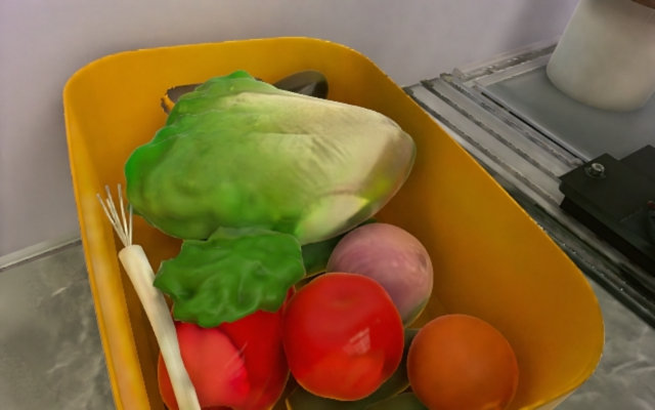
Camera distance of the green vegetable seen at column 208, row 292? About 275 millimeters
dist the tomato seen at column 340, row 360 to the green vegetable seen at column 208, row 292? About 74 millimeters
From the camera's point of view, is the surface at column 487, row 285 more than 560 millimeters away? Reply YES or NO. NO
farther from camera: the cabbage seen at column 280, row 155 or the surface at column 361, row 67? The surface at column 361, row 67
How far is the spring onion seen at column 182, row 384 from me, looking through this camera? About 259 millimeters
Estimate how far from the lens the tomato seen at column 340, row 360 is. About 257 millimeters
